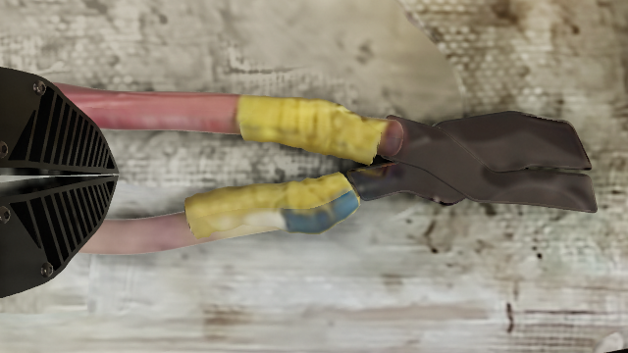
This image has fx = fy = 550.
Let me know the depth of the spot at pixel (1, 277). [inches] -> 4.8 inches
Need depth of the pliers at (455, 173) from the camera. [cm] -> 19.7 centimeters
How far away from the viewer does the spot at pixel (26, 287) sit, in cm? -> 13.1 centimeters
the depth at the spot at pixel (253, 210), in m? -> 0.194 meters
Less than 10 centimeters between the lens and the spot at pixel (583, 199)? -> no
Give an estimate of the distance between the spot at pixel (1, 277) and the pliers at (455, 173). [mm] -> 143 millimeters
